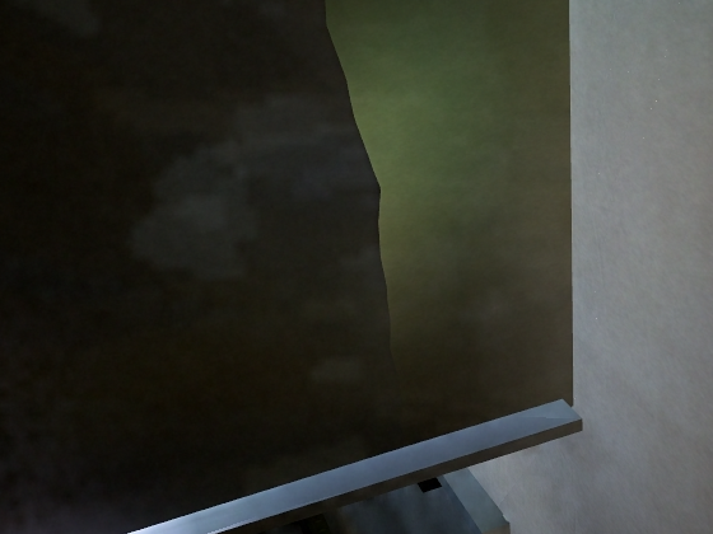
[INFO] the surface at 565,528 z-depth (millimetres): 552
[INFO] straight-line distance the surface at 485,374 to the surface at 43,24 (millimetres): 275
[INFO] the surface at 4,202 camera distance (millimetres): 356
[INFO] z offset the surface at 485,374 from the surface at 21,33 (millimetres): 138
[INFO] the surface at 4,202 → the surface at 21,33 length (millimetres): 68
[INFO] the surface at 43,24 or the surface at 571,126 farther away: surface at 571,126
